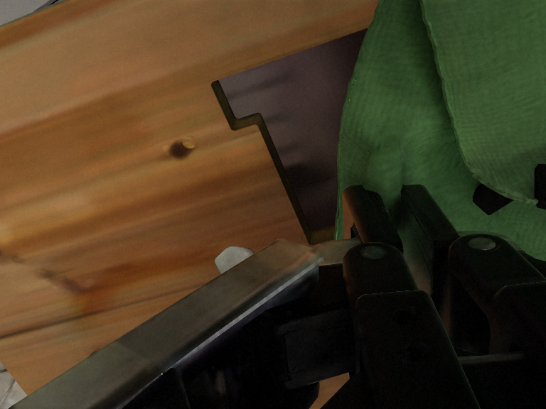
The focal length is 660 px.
the surface at (448, 98)/the surface at (221, 283) farther from lens: the surface at (448, 98)
nearest pick (the surface at (30, 116), the surface at (167, 390)): the surface at (167, 390)
camera range to the surface at (371, 114): 0.162 m
